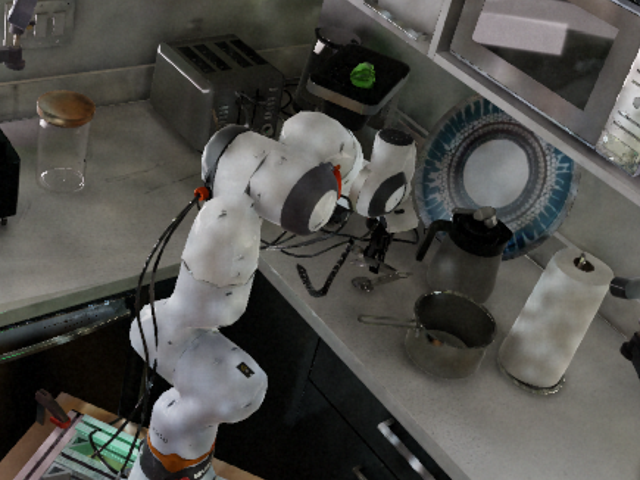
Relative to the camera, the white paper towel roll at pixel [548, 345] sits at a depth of 6.1 feet.
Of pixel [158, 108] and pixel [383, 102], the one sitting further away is pixel [158, 108].
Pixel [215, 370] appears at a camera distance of 4.7 feet.
